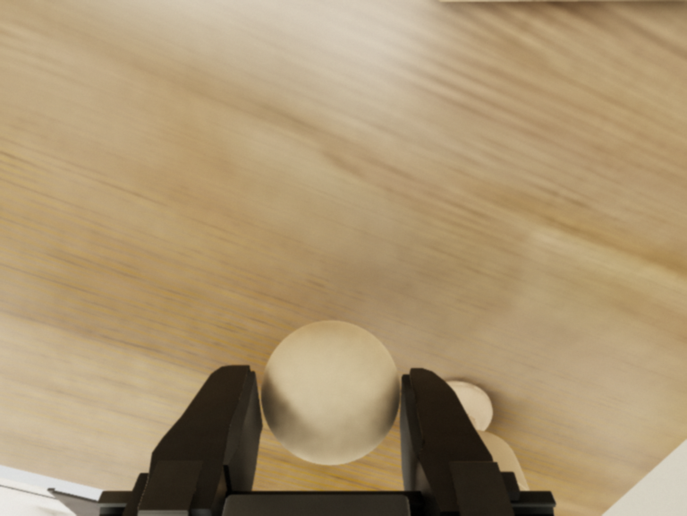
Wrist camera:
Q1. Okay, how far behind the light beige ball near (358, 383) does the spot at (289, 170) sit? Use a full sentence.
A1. The distance from the camera to the spot at (289, 170) exceeds that to the light beige ball near (358, 383) by 2.2 inches.

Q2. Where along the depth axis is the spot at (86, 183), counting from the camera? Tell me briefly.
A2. The spot at (86, 183) sits 7.4 inches from the camera.

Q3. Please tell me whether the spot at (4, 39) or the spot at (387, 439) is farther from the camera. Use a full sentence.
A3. Between the spot at (4, 39) and the spot at (387, 439), the one lying at greater depth is the spot at (387, 439).

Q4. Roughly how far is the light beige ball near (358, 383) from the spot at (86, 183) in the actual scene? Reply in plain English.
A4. Straight-line distance, the light beige ball near (358, 383) to the spot at (86, 183): 5.2 inches.

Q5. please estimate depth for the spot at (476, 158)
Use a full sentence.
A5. The distance between the lens and the spot at (476, 158) is 7.2 inches.

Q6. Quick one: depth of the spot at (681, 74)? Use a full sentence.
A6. In this image, the depth of the spot at (681, 74) is roughly 6.6 inches.

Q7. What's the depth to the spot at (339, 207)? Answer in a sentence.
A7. The distance between the camera and the spot at (339, 207) comes out to 7.6 inches.

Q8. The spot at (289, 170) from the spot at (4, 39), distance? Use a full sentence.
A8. The estimated distance from the spot at (4, 39) to the spot at (289, 170) is 4.0 inches.

